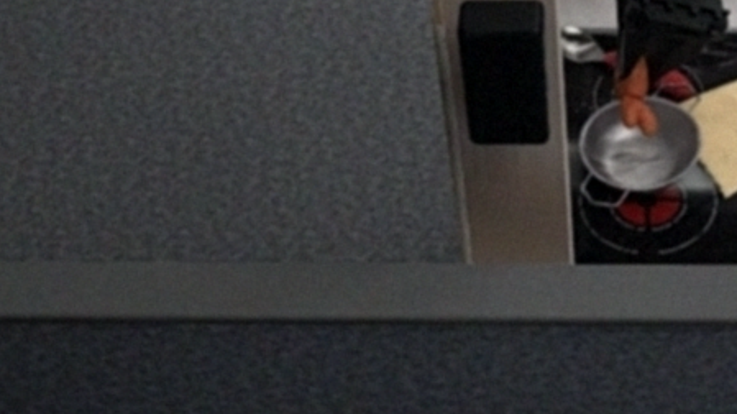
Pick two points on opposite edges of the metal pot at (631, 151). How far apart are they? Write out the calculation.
True size ≈ 9.8 cm
Edge pixels: (584, 164), (697, 125)
Size in the image = √((697 - 584)² + (164 - 125)²) = 120 px
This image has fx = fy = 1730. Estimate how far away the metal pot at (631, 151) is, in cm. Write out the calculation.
Depth = focal length × true size / size in the image = 1730 × 9.8 / 120 = 141.3 cm
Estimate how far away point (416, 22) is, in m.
2.44
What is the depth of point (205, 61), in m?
2.40
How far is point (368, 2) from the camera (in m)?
2.47
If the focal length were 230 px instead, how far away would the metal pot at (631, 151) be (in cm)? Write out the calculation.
Depth = focal length × true size / size in the image = 230 × 9.8 / 120 = 18.8 cm
